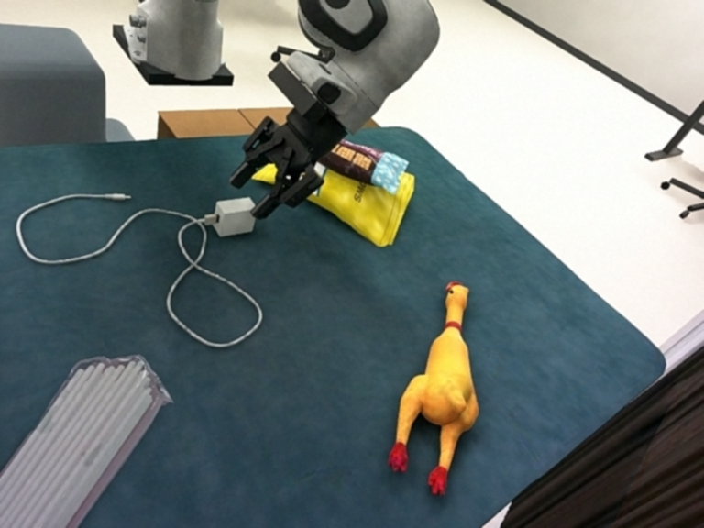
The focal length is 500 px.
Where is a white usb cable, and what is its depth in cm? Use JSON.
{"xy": [108, 245], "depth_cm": 60.9}
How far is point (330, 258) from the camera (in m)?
0.728
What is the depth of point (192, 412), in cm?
49.3
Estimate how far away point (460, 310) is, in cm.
70.1
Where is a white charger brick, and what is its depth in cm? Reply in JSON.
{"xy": [236, 218], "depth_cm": 67.8}
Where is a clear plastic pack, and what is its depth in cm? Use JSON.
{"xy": [113, 396], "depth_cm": 45.5}
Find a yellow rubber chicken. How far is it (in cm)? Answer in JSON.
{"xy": [445, 405], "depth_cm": 54.4}
